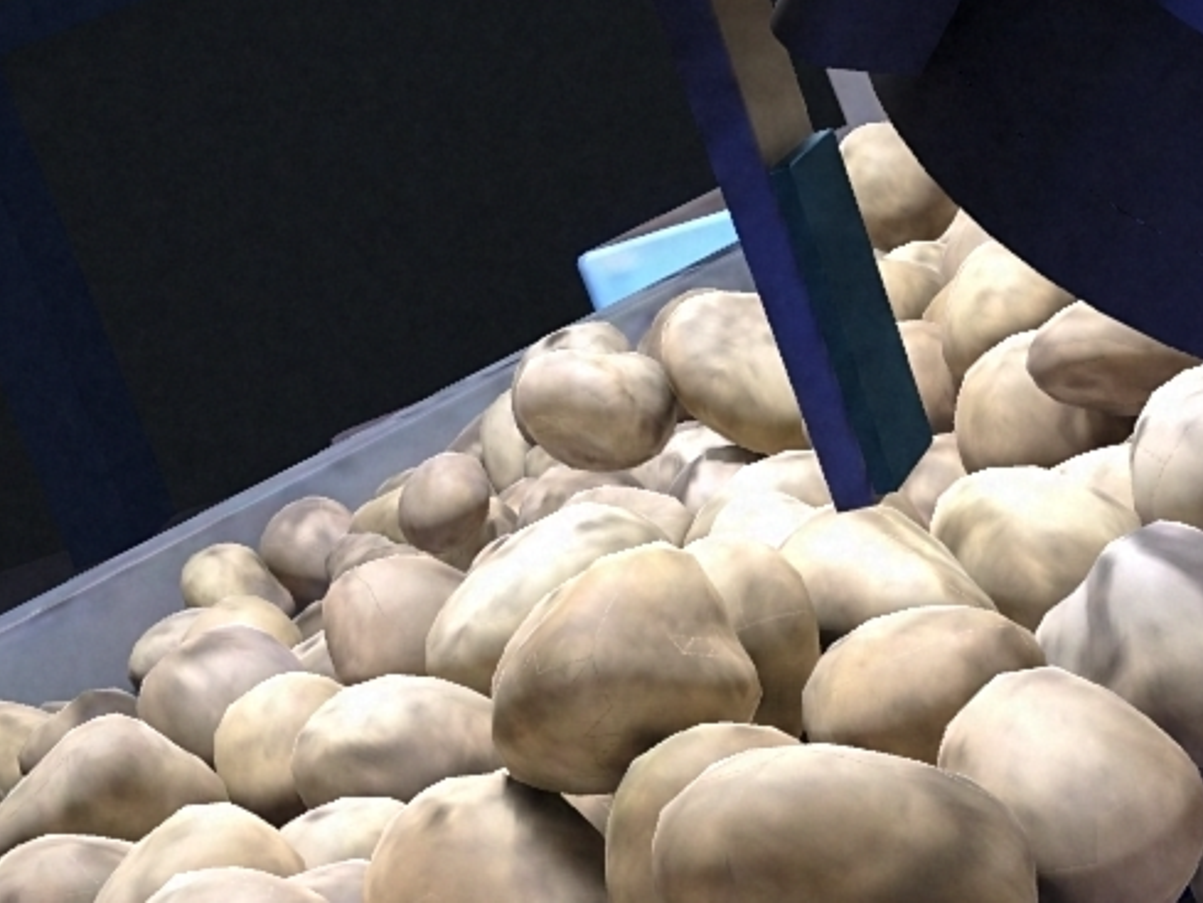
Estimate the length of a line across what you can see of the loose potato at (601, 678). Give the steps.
Real size ~ 4.7 cm
Endpoints: (492, 734), (728, 614)
Size in pixels = sqrt((728 - 492)**2 + (734 - 614)**2) = 265 px
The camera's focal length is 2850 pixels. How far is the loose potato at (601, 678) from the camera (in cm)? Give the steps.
Distance = focal length * real size / size in pixels = 2850 * 4.7 / 265 = 50.5 cm
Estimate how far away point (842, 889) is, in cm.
41.7
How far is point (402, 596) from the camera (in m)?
0.751
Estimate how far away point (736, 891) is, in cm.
41.9
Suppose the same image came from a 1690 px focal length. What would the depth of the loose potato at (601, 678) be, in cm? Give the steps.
Distance = focal length * real size / size in pixels = 1690 * 4.7 / 265 = 30.0 cm
